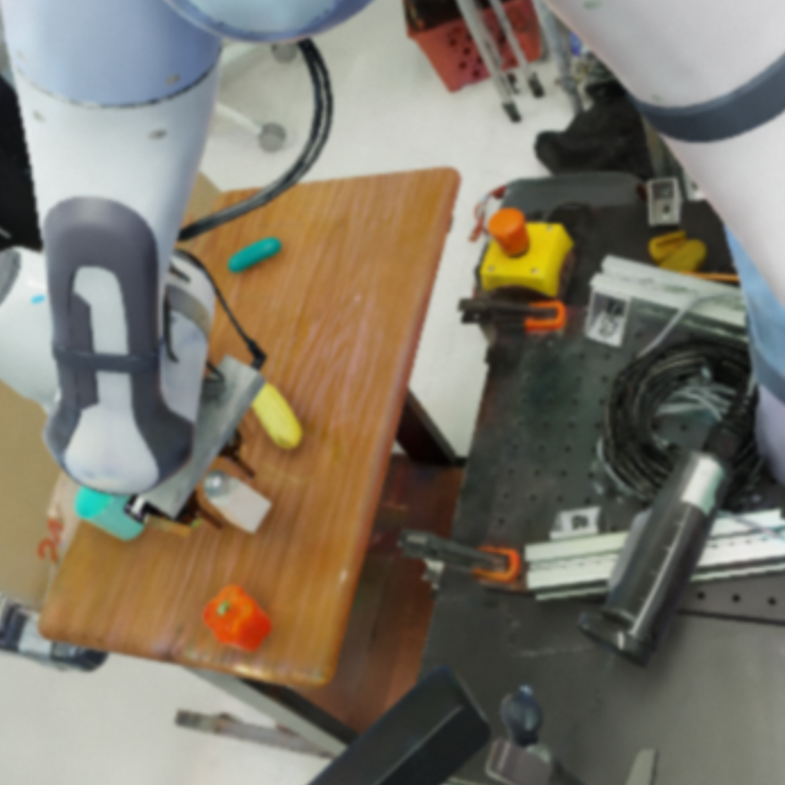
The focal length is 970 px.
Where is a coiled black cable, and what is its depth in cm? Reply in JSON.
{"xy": [713, 363], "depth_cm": 84.2}
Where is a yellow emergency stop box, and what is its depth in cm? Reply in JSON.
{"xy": [521, 274], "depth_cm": 98.8}
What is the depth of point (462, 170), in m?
2.251
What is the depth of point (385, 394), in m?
0.985
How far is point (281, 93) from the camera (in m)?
2.752
